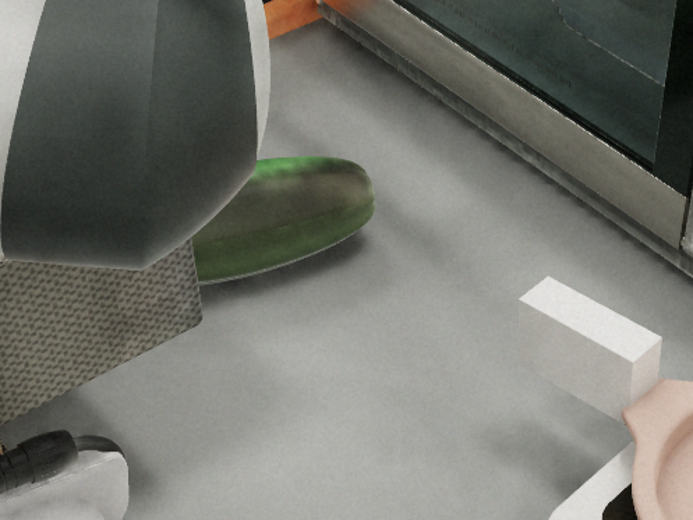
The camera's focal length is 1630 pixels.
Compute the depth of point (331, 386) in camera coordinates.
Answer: approximately 0.752 meters
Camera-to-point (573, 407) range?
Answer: approximately 0.733 meters
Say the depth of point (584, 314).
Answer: approximately 0.665 meters
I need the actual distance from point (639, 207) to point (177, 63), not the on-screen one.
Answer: approximately 0.477 meters
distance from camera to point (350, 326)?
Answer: approximately 0.783 meters
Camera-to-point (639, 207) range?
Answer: approximately 0.795 meters
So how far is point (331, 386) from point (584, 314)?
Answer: approximately 0.140 meters
